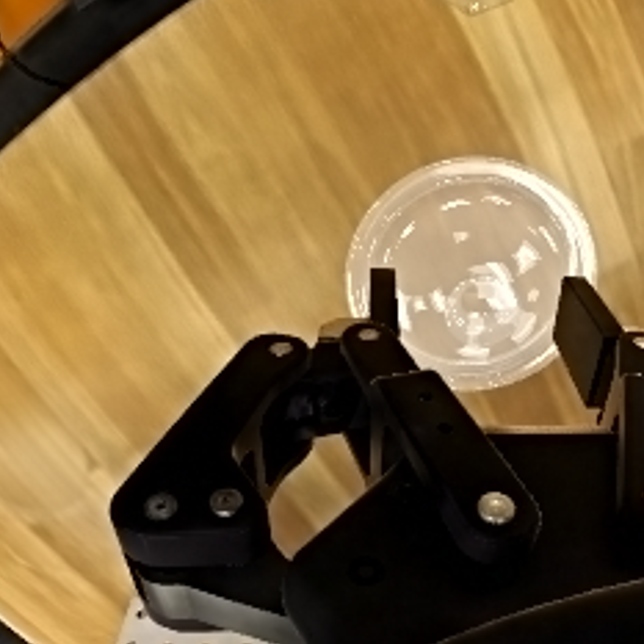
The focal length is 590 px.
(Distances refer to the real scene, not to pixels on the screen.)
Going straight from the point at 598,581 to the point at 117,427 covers 25 centimetres.
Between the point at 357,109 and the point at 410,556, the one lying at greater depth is the point at 357,109.
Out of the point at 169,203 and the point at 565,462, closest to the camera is the point at 565,462.
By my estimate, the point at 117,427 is 27 centimetres from the camera.
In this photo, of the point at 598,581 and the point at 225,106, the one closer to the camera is the point at 598,581.
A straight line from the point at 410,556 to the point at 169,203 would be 18 centimetres long.
